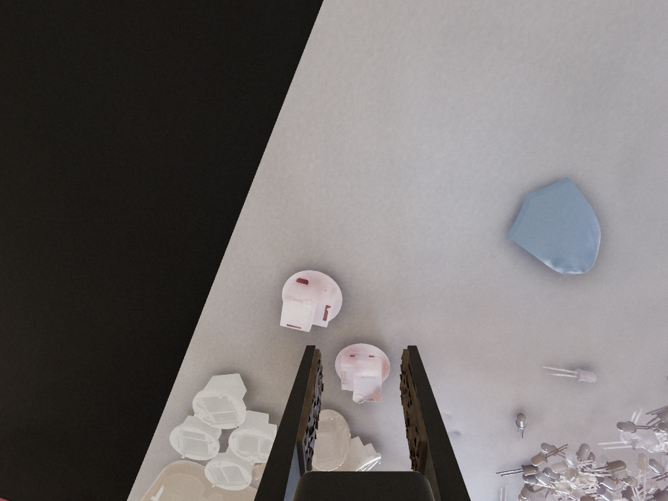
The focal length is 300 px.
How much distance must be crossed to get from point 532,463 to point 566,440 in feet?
0.080

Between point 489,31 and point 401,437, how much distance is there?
0.683 ft

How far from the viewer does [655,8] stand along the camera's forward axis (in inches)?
3.64

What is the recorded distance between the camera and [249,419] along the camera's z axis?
18.5cm

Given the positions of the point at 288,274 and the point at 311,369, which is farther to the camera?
the point at 288,274

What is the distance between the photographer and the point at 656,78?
0.099 metres

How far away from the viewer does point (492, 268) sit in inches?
5.25

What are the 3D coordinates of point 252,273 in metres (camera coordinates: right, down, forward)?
(-0.040, 0.011, 0.153)

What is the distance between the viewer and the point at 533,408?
159mm

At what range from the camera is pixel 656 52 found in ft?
0.316

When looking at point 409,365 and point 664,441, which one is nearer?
point 409,365

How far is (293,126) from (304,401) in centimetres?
10.5

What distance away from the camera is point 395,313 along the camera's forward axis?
0.150 m

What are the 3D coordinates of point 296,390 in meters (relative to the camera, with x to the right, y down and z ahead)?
(-0.014, 0.053, 0.114)

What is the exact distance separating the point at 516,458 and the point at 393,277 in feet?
0.481

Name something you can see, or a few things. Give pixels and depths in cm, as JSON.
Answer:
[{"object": "white plastic cap", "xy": [190, 434], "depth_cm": 18.6}, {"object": "small blue scrap", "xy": [566, 248], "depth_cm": 11.5}, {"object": "pale pink plastic fitting", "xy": [356, 367], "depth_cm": 14.9}]

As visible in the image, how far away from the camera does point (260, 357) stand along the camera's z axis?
0.569 ft
